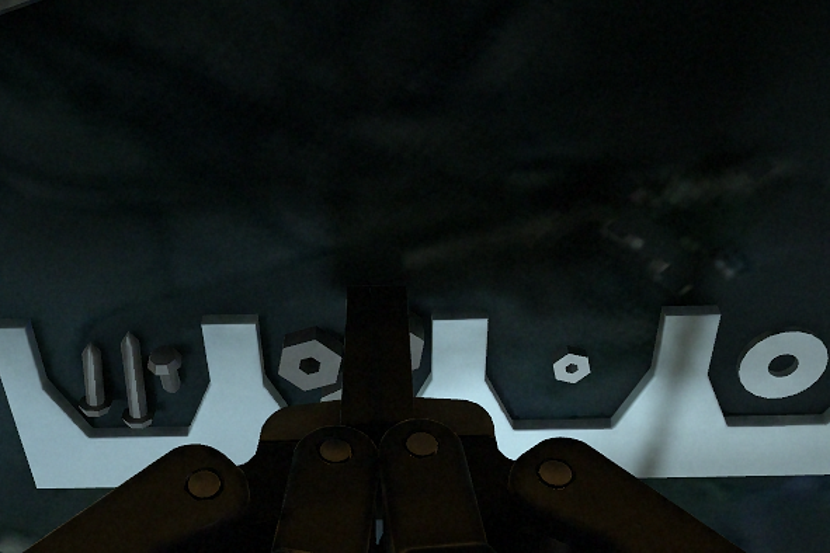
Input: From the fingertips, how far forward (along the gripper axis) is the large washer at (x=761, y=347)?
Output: 0.9 inches
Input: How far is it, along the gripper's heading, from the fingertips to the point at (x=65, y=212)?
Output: 1.0 inches
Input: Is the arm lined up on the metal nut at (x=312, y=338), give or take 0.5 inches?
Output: no
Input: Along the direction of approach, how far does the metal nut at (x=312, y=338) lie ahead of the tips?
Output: 0.8 inches
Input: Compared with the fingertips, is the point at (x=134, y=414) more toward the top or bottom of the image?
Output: bottom
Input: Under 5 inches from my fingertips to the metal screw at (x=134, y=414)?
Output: yes
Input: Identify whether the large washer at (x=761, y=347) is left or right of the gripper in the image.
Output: right
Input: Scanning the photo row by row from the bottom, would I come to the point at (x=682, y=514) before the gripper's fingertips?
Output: yes
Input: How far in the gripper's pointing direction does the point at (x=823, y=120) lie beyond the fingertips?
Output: 1.0 inches
